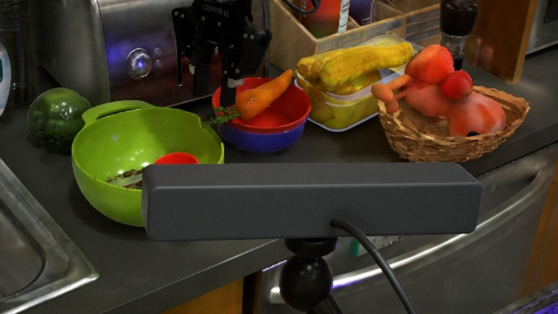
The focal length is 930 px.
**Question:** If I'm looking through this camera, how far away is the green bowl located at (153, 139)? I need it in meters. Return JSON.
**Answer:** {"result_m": 1.22}

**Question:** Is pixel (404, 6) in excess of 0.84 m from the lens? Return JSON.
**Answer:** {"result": true}

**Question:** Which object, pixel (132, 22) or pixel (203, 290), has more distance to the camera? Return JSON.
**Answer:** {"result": "pixel (132, 22)"}

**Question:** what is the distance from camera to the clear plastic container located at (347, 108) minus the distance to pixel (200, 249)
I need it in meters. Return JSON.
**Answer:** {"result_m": 0.21}

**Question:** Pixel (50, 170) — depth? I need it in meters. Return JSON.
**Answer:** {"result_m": 1.24}

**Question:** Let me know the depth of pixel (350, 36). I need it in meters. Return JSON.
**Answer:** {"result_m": 1.46}

